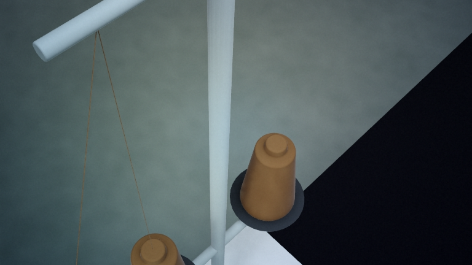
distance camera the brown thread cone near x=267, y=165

55.3 cm.

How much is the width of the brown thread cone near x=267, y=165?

5.5 cm.

